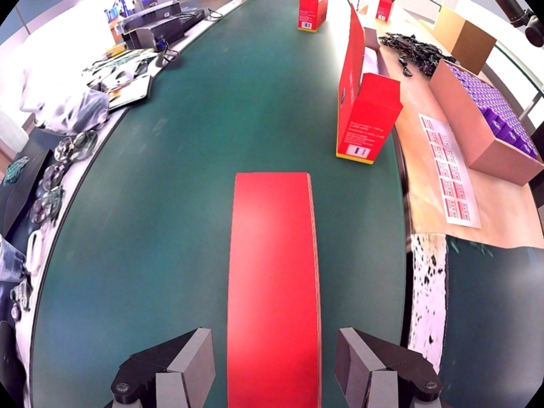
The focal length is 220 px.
[request] Report the depth value at the dark angular panel at (32, 174).
[reply] 225 mm
[request] Need depth of the white sticker sheet at (456, 202) from the camera.
[reply] 207 mm
[request] how far the white bag at (64, 113) from the cardboard battery tray at (475, 135)
[reply] 624 mm
[request] the red box at (276, 205) vs the cardboard battery tray at (475, 135), which is further away
[reply] The cardboard battery tray
[request] What's the z-distance of the white bag at (64, 113) from the camera?
[reply] 226 mm
[request] I need to know which is nearer the camera, point (416, 109) or point (159, 28).
[reply] Point (416, 109)
[request] Which sits in front relative to the camera, point (504, 277) or point (435, 92)?
[reply] Point (504, 277)
[request] distance from camera to point (463, 315)?
[reply] 152 mm
